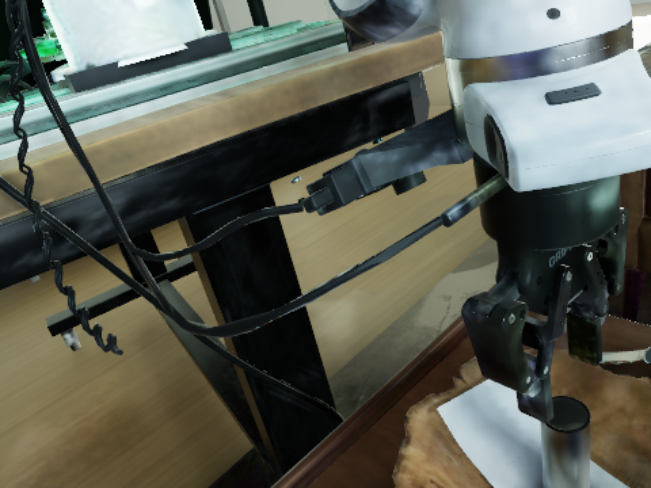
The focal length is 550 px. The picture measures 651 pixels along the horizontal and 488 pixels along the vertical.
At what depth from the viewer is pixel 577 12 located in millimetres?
221

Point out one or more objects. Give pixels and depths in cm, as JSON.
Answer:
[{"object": "long black cable", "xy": [90, 251], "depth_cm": 48.6}]

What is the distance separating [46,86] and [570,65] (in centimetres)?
31.3

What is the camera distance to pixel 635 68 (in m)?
0.223

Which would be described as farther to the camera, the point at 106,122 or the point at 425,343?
the point at 425,343

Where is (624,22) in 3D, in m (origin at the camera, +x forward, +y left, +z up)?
(0.231, -0.130, 0.096)

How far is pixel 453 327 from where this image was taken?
0.605 m

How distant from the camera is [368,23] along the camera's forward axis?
0.987ft

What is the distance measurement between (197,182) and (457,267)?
3.650 ft

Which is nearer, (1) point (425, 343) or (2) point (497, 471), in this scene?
(2) point (497, 471)

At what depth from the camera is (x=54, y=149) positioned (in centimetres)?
50.2

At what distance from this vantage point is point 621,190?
97.3 cm

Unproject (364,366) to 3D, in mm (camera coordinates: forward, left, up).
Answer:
(1256, -90, -282)

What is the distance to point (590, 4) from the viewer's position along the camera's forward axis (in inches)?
8.73

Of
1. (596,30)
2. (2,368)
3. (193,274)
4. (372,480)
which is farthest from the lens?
(193,274)

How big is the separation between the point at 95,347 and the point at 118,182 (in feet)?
4.227

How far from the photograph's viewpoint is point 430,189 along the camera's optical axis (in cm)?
210.5

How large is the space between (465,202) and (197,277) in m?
1.747
